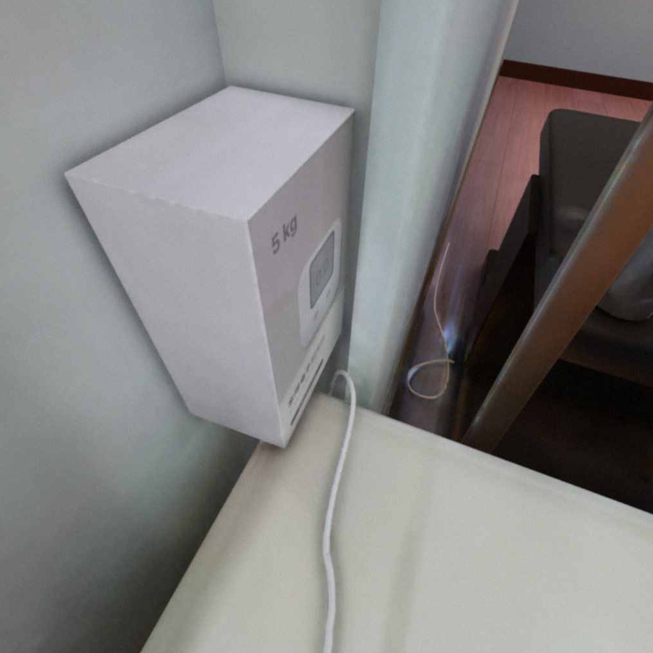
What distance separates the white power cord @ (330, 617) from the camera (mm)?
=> 182 mm from the camera.
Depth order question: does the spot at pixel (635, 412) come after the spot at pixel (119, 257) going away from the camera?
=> Yes.
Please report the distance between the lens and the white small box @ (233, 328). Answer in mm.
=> 167 mm or so.
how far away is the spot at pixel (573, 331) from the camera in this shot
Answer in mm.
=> Depth: 310 mm.
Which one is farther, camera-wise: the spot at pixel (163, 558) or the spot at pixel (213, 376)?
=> The spot at pixel (163, 558) is further.
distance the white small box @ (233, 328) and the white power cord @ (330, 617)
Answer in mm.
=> Close to 144 mm.
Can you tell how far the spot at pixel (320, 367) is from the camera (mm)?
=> I'd say 280 mm.
